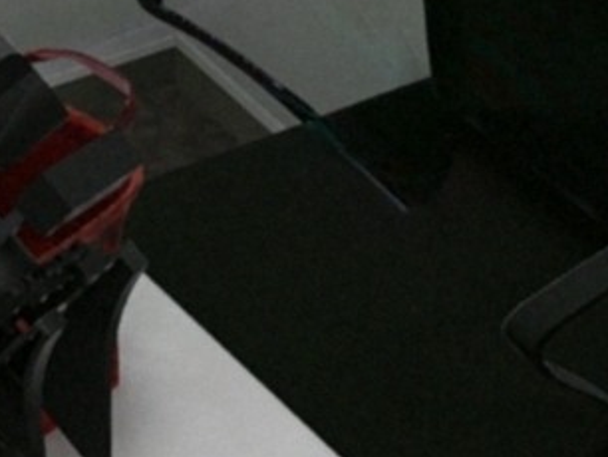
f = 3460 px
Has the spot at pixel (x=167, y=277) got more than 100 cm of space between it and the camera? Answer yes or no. yes
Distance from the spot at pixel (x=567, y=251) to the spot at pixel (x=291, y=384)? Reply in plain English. I'd say 30 cm.
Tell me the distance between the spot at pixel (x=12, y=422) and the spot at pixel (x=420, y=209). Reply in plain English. ~116 cm
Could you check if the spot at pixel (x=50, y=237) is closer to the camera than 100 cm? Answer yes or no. no
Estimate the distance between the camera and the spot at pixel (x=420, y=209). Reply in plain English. I'd say 294 cm.
